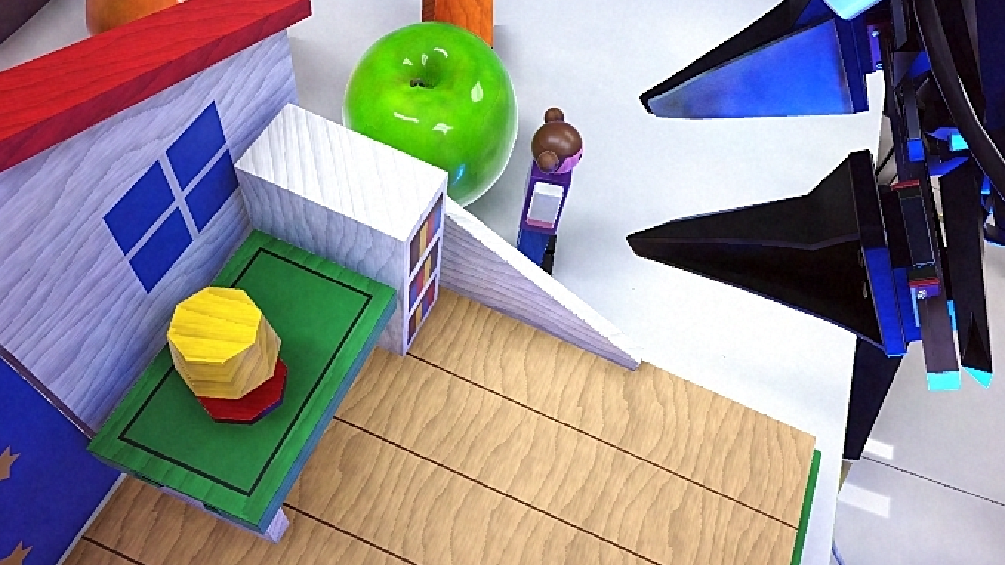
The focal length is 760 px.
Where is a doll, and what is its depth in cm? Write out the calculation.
Pixel: (536, 212)
Edge pixels: (525, 184), (567, 195)
Apparent size = sqrt((567 - 525)^2 + (195 - 184)^2) = 43 px
Actual size: about 1.7 cm
Depth = focal length * actual size / apparent size = 760 * 1.7 / 43 = 30.0 cm
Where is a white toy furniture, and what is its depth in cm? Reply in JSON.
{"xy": [305, 184], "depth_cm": 20.2}
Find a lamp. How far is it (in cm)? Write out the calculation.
Pixel: (240, 364)
Edge pixels: (187, 384), (270, 325)
Apparent size = sqrt((270 - 187)^2 + (384 - 325)^2) = 102 px
Actual size: about 2.2 cm
Depth = focal length * actual size / apparent size = 760 * 2.2 / 102 = 16.4 cm
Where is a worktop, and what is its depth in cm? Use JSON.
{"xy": [166, 442], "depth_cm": 18.9}
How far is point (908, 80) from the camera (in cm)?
20.9
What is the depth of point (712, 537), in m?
0.250
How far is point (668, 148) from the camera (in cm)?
40.8
